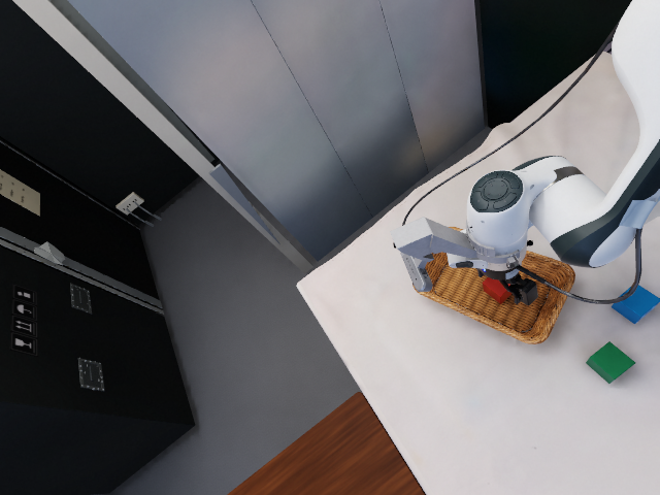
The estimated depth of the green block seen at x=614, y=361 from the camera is 67.5 cm.
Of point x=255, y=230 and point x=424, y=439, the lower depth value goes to point x=424, y=439.
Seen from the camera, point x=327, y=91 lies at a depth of 139.9 cm.
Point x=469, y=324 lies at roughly 85.3 cm from the camera.
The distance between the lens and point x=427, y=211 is 104.1 cm.
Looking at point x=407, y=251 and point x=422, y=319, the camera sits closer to point x=407, y=251.
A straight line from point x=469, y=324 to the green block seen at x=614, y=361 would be 26.8 cm long.
